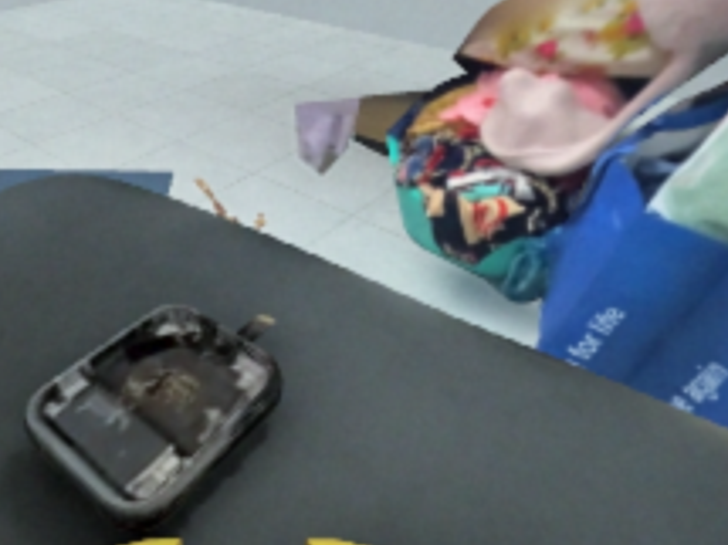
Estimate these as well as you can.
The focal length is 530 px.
How far is the lilac cloth at <316, 130> from me, looking through this camera?
Answer:
1.635 m.
Straight-line distance, the point at <655, 123> to the point at <722, 133>?
Answer:
Somewhere around 0.197 m.
Assess if the blue shopping bag at <722, 343> is at a larger distance from the camera than the point at <116, 357>. (Y/N)
Answer:
Y
how far away is the point at <421, 164> from the camera in this shot
Answer:
That's 1.135 m.
Find which of the point at <631, 184> and the point at <496, 106> lies farther from the camera.
Answer:
The point at <496, 106>.
Range to the point at <655, 123>?
Answer:
Maybe 0.994 m.
